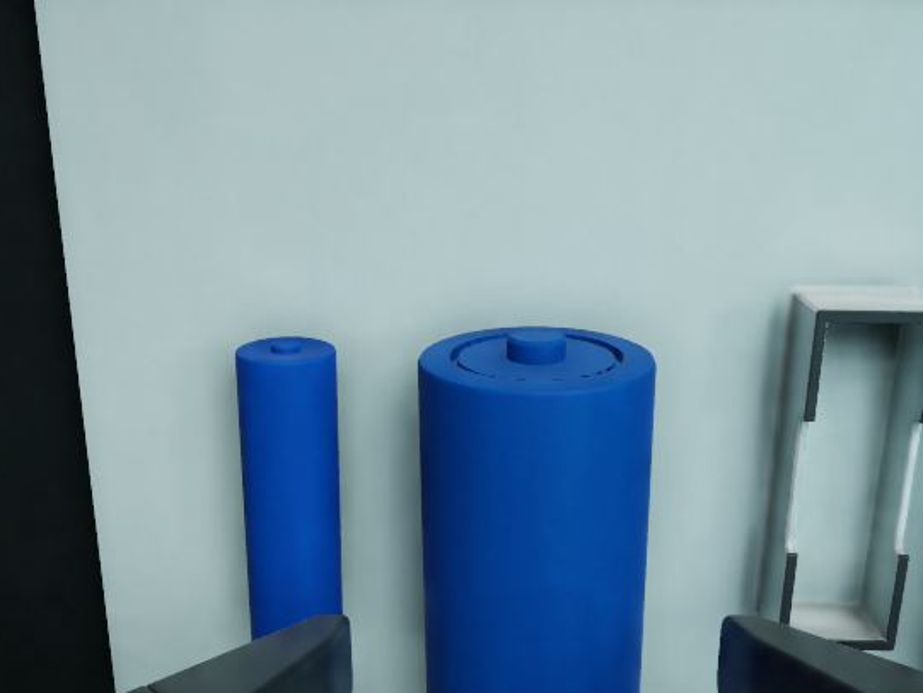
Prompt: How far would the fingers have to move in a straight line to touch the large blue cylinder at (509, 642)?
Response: roughly 0.016 m

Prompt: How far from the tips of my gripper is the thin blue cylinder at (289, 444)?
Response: 0.049 m from the fingertips.

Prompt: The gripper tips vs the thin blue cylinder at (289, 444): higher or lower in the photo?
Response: The gripper tips are lower in the photo.

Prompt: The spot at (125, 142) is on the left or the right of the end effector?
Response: Looks like left.

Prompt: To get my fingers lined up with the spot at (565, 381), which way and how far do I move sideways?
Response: Roughly 0.004 m to the right for the spot at (565, 381).

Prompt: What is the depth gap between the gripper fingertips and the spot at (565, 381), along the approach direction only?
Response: Roughly 0.017 m.

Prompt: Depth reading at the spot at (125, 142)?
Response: It's roughly 0.151 m from the lens.

